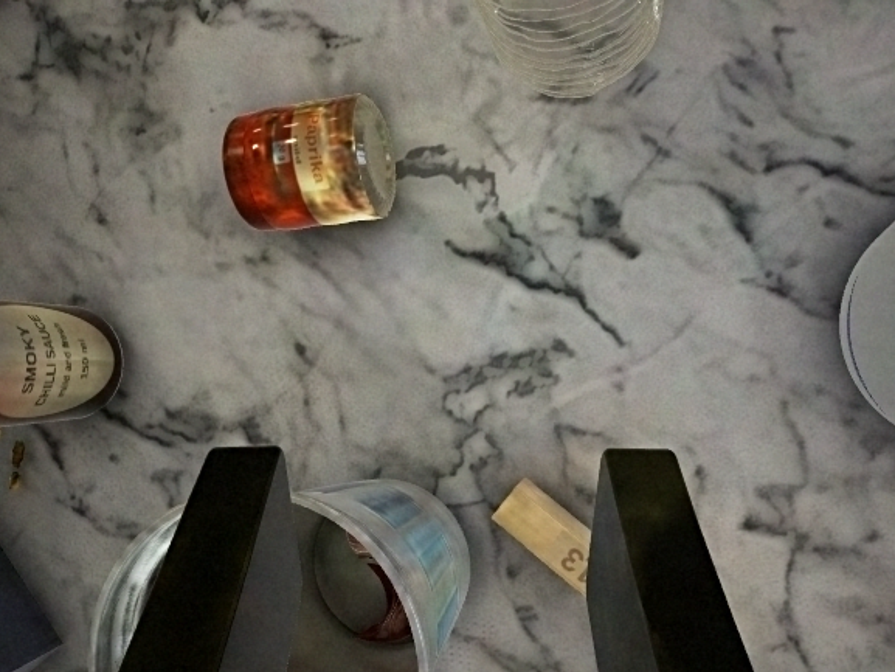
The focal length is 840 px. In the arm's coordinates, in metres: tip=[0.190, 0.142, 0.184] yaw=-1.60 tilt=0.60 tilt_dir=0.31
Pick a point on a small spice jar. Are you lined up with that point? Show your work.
Small spice jar: pixel (311, 157)
Going straight down, the gripper lands at: (587, 400)
Gap right in the picture ≈ -0.092 m
Gap up in the picture ≈ 0.085 m
Picture right, in the arm's axes = (cos(yaw), sin(yaw)) = (cos(-1.60), sin(-1.60)) = (-0.029, -1.000)
Picture up, in the arm's axes = (-sin(yaw), cos(yaw)) = (1.000, -0.029)
Move = gap right × picture right + gap up × picture up = -0.092 × (-0.029, -1.000) + 0.085 × (1.000, -0.029) = (0.088, 0.090) m
Target = tip + move = (0.190, 0.142) + (0.088, 0.090) = (0.278, 0.232) m
Distance to move = √(0.088² + 0.090²) = 0.126 m
Lined up (within 0.02 m)? 0.126 ≥ 0.02, so no
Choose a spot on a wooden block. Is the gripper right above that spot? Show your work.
Wooden block: pixel (565, 534)
Going straight down, the gripper lands at: (587, 400)
Gap right in the picture ≈ -0.006 m
Gap up in the picture ≈ -0.046 m
Picture right, in the arm's axes = (cos(yaw), sin(yaw)) = (cos(-1.60), sin(-1.60)) = (-0.029, -1.000)
Picture up, in the arm's axes = (-sin(yaw), cos(yaw)) = (1.000, -0.029)
Move = gap right × picture right + gap up × picture up = -0.006 × (-0.029, -1.000) + (-0.046) × (1.000, -0.029) = (-0.046, 0.007) m
Target = tip + move = (0.190, 0.142) + (-0.046, 0.007) = (0.144, 0.149) m
Distance to move = √((-0.046)² + 0.007²) = 0.047 m
Lined up (within 0.02 m)? 0.047 ≥ 0.02, so no
